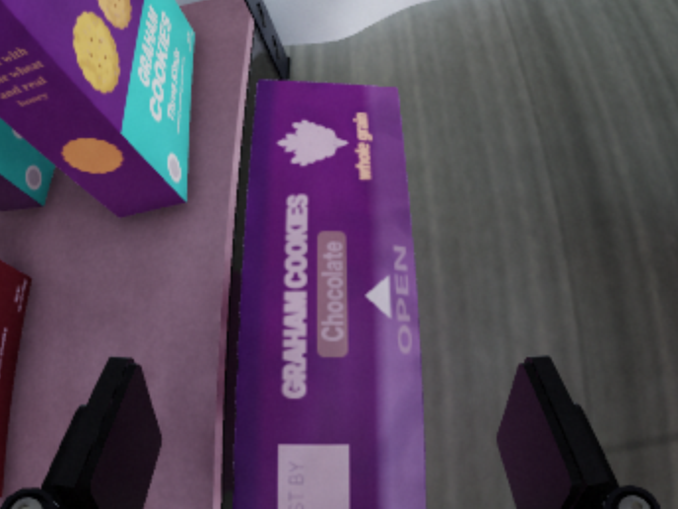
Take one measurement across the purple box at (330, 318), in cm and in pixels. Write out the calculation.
True span ≈ 4.5 cm
Opposite edges: (238, 318), (417, 318)
Span in pixels = 417 - 238 = 179 px
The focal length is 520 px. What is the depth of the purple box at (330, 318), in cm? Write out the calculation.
Distance = focal length · true span / span in pixels = 520 · 4.5 / 179 = 13.1 cm
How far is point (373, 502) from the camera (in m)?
0.108
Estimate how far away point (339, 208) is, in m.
0.139
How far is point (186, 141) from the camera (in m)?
0.296
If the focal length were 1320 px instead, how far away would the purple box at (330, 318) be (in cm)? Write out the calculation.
Distance = focal length · true span / span in pixels = 1320 · 4.5 / 179 = 33.2 cm
